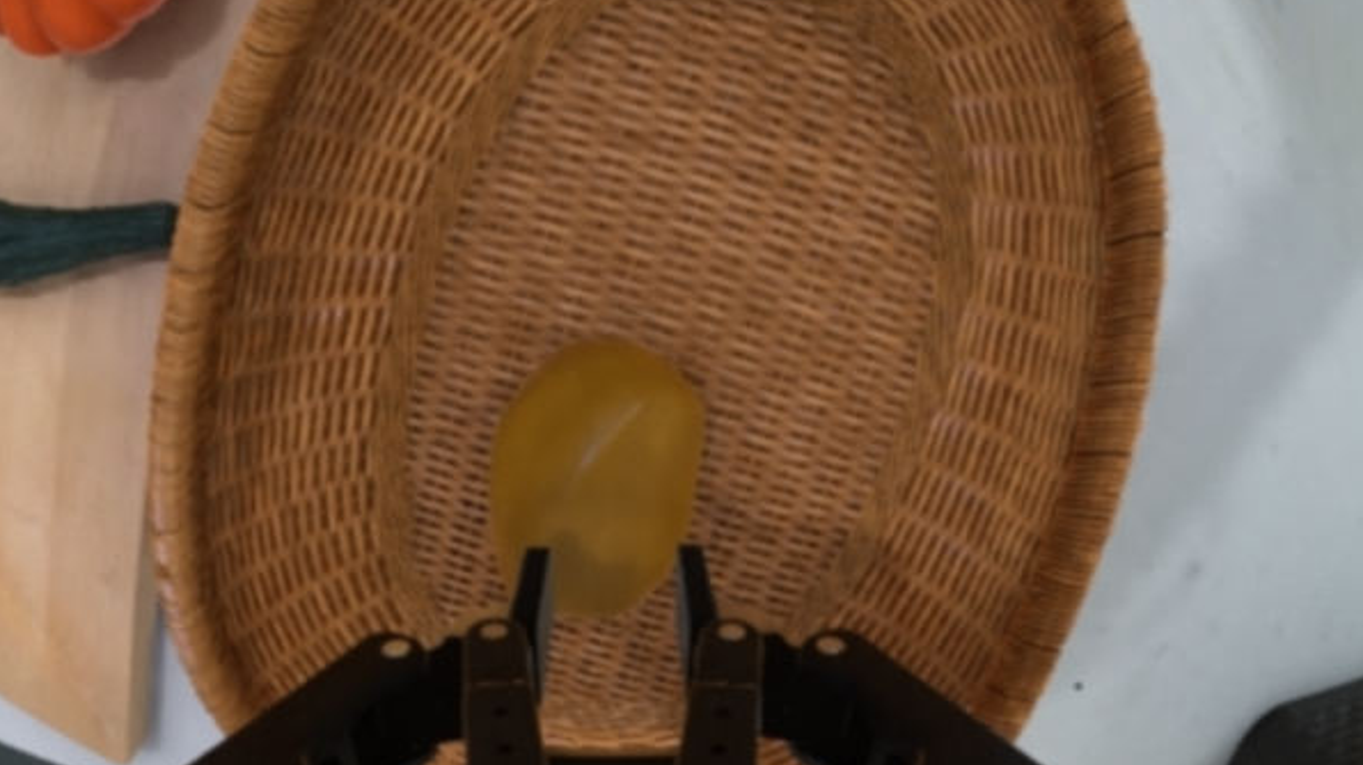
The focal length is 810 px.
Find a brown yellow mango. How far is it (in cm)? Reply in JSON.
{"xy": [564, 468], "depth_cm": 20.7}
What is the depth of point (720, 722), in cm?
11.1
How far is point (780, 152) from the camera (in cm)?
25.1
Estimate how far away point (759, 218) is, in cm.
25.6
